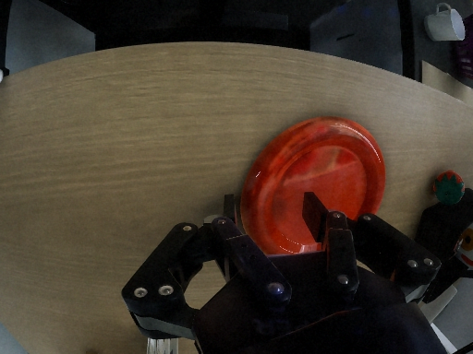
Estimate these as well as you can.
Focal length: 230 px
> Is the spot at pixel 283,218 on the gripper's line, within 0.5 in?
no
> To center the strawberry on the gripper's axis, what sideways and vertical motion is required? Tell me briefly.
9.1 in right and 0.2 in up.
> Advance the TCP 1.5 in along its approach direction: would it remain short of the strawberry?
no
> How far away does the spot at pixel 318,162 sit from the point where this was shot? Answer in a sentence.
It's 6.9 in away.
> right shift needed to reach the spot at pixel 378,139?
yes
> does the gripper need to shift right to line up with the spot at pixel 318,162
yes
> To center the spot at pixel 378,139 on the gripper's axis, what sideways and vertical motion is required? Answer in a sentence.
Move the gripper 4.3 in right and 1.9 in up.
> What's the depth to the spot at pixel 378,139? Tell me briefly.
7.1 in or so.
